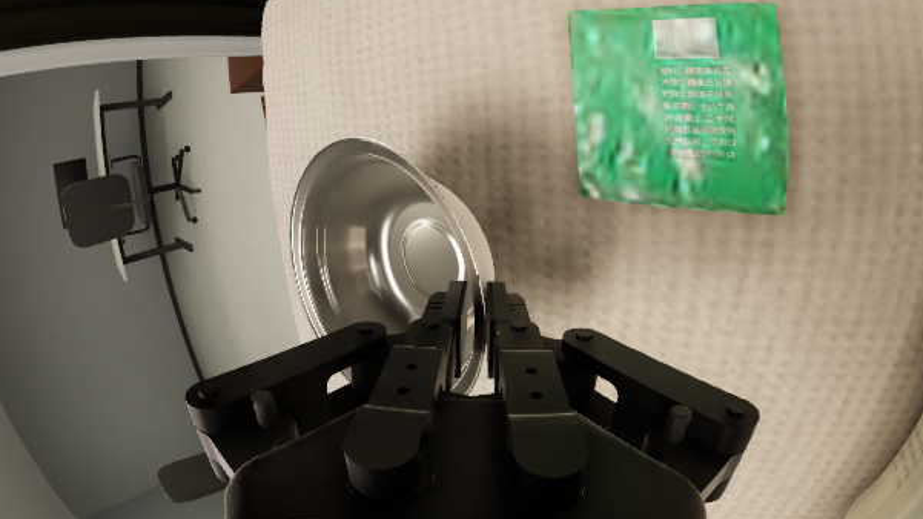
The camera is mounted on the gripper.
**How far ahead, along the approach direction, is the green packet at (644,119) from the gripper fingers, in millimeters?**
24 millimeters.

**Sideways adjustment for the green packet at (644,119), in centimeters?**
7.1 centimeters to the right.

